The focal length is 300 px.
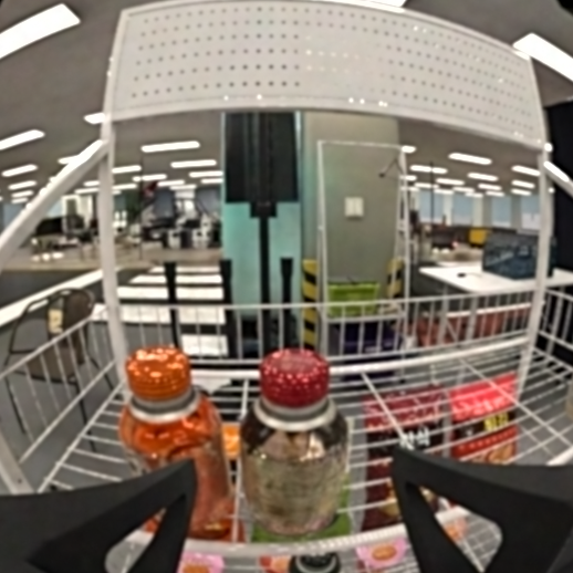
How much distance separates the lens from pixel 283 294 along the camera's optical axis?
157.3 centimetres

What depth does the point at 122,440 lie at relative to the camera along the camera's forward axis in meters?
0.139

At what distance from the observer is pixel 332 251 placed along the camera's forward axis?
1970 mm

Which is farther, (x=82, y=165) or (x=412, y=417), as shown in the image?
(x=412, y=417)

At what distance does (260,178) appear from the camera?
44.83 inches

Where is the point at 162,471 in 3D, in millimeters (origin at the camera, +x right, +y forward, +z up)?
(-35, 69, -53)

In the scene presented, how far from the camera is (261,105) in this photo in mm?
305

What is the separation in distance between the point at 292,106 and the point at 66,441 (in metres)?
1.727

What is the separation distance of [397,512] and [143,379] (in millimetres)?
451

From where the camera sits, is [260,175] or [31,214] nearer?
[31,214]

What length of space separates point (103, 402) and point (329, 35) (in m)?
1.997

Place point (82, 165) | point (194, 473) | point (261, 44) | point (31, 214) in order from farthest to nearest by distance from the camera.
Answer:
point (261, 44) > point (82, 165) > point (31, 214) > point (194, 473)

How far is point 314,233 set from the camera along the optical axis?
1935 millimetres

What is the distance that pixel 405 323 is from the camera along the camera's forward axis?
1787 mm

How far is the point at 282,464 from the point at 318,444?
0.021m

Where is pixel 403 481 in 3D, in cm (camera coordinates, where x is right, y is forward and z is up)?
(3.9, 8.0, -6.6)

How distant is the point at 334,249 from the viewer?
1.968m
